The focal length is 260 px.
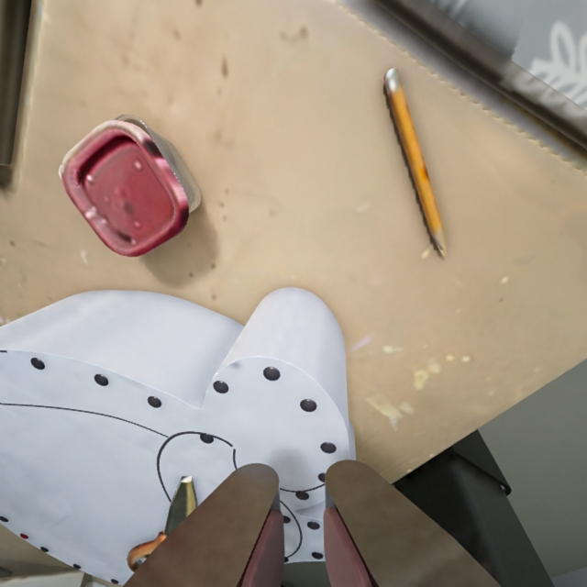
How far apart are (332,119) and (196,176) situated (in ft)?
0.353

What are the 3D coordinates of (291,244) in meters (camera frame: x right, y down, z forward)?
(-0.002, -0.040, 0.213)

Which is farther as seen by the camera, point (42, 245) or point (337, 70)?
point (42, 245)

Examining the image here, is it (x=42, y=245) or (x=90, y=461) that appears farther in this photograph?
(x=42, y=245)

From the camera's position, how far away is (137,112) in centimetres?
19.2

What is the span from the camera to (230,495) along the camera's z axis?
0.308ft

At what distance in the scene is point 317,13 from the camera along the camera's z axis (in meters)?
0.156

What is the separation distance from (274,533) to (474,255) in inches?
8.19

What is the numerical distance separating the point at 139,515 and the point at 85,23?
1.228 feet

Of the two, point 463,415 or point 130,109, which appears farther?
point 463,415

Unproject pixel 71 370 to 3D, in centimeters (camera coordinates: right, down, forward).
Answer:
(-14.0, 4.8, 16.6)

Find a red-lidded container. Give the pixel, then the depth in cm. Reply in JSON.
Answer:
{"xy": [134, 168], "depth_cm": 16.6}

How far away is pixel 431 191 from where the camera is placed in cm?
17.6

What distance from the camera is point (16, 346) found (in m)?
0.170

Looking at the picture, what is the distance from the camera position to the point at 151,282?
24.8cm

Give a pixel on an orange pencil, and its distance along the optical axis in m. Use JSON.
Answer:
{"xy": [398, 97], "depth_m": 0.159}

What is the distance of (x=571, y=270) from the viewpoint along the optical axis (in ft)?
0.624

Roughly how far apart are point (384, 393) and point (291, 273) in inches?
5.95

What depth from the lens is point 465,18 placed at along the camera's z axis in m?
0.134
